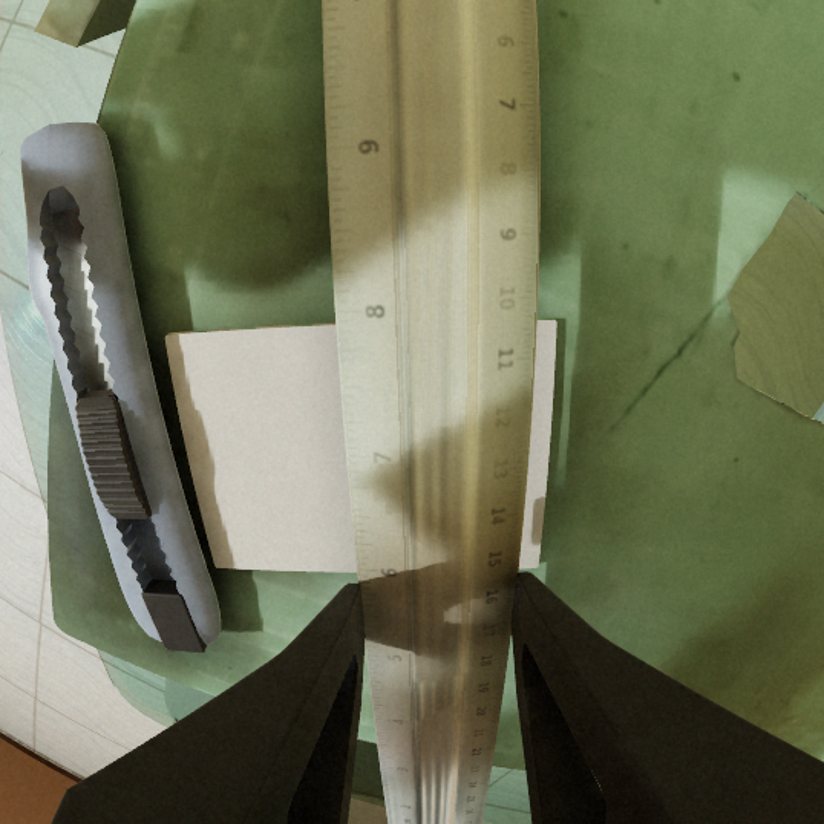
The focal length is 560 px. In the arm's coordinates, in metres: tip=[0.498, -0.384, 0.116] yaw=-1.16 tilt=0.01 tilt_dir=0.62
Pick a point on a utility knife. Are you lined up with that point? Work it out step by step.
Utility knife: at (134, 480)
Spot straight below the gripper: (436, 526)
Error right in the image: about -0.071 m
Error up in the image: about 0.019 m
Image right, in the arm's axes = (cos(yaw), sin(yaw)) = (cos(-1.16), sin(-1.16)) = (0.399, -0.917)
Image up, in the arm's axes = (-sin(yaw), cos(yaw)) = (0.917, 0.399)
Move = error right * image right + error up * image up = -0.071 * (0.399, -0.917) + 0.019 * (0.917, 0.399) = (-0.011, 0.073) m
Goal = tip + move = (0.498, -0.384) + (-0.011, 0.073) = (0.487, -0.311) m
Distance to move = sqrt((-0.011)^2 + 0.073^2) = 0.074 m
Lined up (within 0.02 m)? 0.074 >= 0.02, so no
